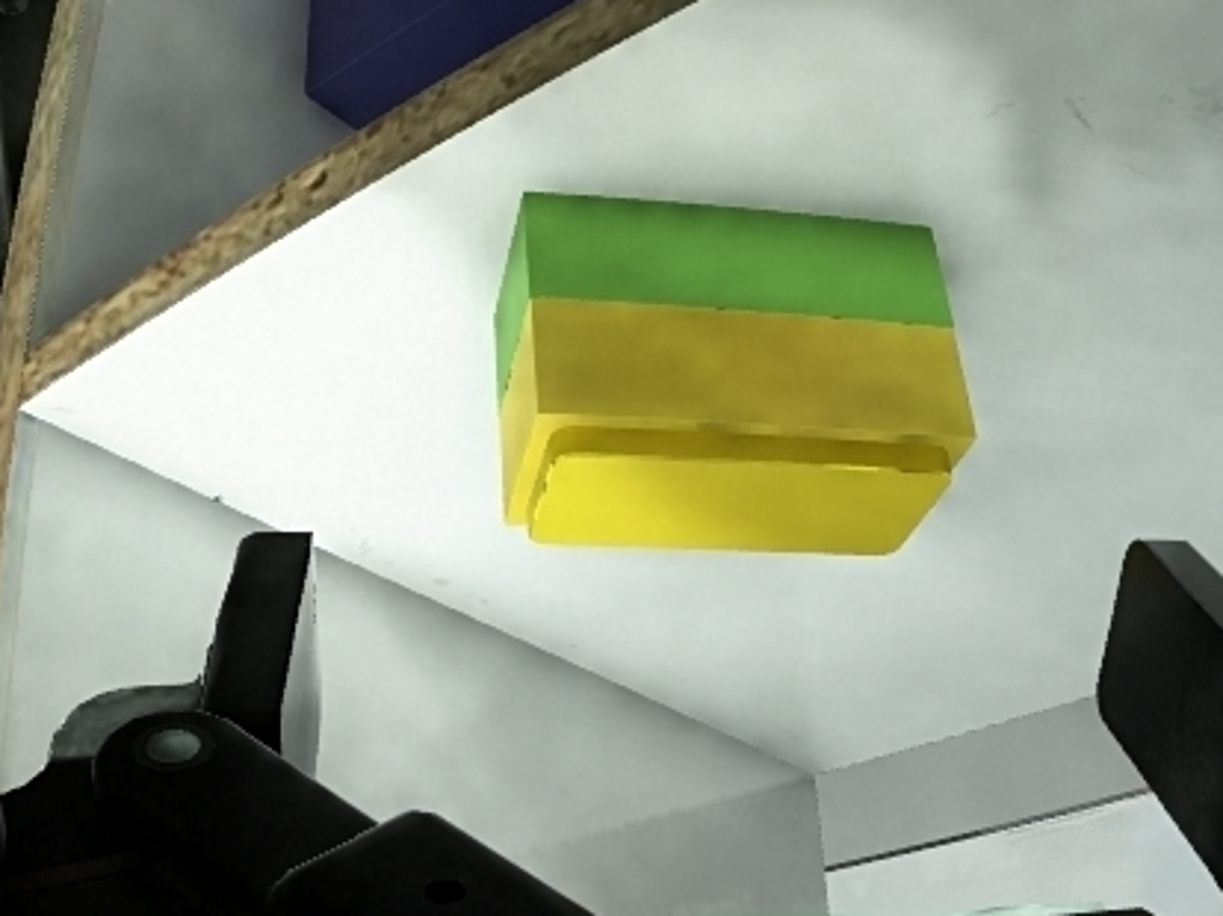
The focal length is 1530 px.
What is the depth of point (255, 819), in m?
0.10
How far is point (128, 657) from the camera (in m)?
0.27
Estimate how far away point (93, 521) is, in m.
0.27
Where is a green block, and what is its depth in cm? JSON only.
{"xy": [701, 264], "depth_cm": 21.6}
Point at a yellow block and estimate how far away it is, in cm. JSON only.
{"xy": [630, 441], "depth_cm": 20.4}
